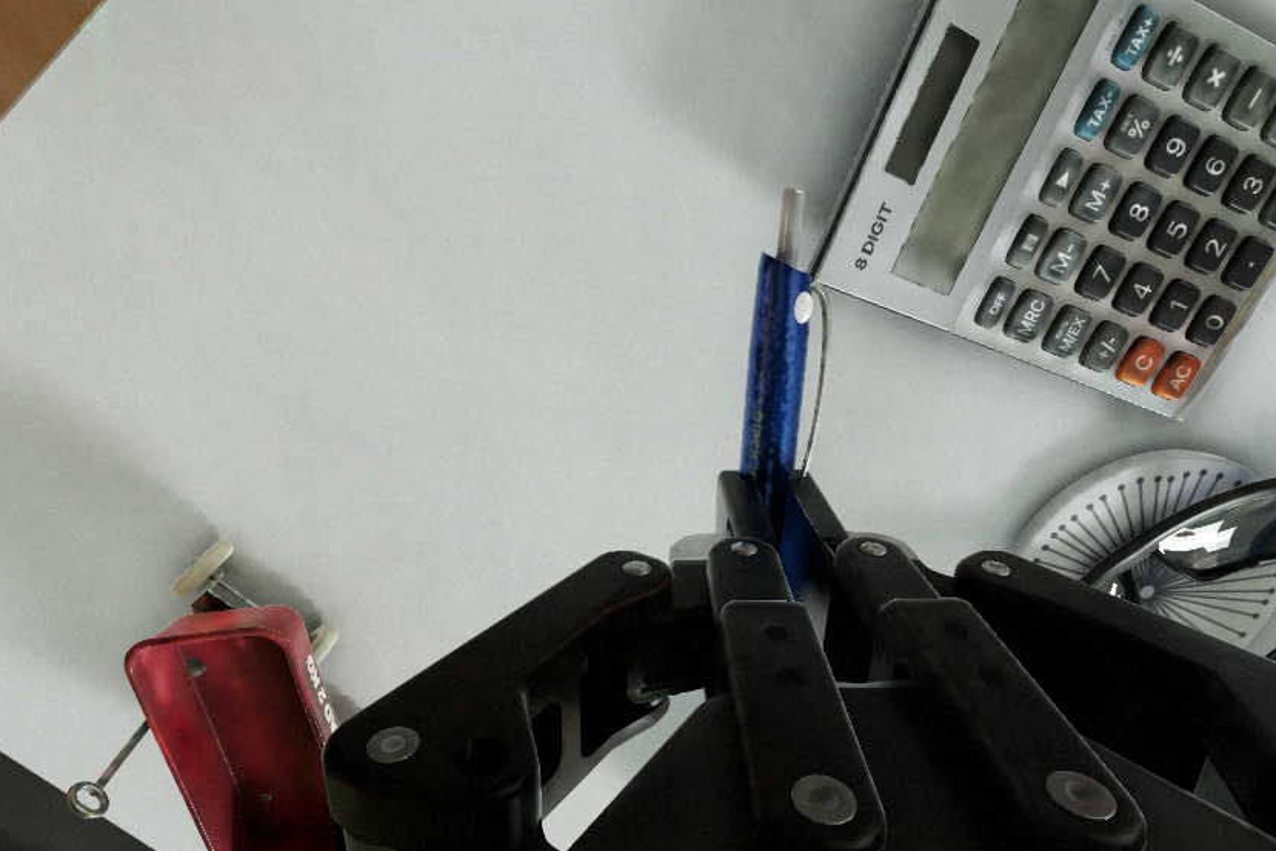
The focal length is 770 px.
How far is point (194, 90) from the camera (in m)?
0.204
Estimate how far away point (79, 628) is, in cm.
26.3
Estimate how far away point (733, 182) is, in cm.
22.1
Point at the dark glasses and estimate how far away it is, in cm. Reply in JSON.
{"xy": [1179, 545], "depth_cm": 26.4}
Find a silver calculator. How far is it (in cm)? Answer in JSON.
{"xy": [1127, 176], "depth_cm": 21.3}
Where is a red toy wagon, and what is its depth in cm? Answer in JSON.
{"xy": [253, 680], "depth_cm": 24.6}
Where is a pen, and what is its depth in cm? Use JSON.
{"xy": [774, 307], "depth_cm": 14.4}
